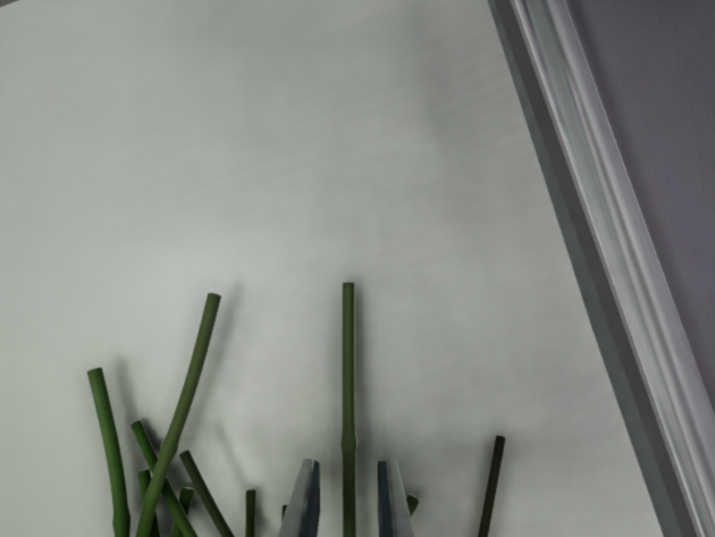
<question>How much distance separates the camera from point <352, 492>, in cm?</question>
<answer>~17.2 centimetres</answer>
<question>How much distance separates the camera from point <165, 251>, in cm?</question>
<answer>~18.6 centimetres</answer>
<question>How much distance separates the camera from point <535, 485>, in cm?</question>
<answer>~18.8 centimetres</answer>
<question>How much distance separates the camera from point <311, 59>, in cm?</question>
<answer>~18.3 centimetres</answer>
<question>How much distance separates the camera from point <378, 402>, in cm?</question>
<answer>~18.7 centimetres</answer>
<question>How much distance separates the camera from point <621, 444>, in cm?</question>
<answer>~18.7 centimetres</answer>
